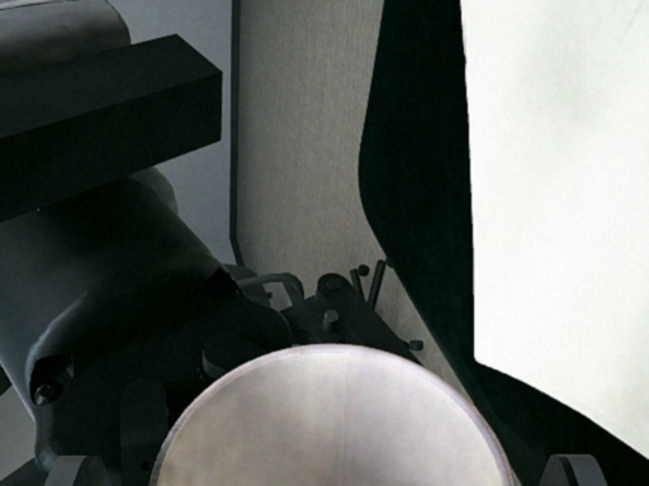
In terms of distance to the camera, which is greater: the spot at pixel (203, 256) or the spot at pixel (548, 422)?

spot at pixel (548, 422)

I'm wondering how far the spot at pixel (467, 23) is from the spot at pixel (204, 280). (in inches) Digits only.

11.9

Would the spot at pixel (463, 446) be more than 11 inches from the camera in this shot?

No

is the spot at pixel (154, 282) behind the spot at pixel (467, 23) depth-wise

No

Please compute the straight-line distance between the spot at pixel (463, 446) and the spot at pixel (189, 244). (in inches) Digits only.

4.0

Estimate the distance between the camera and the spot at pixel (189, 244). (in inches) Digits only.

7.4

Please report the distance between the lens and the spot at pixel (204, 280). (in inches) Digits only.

7.5

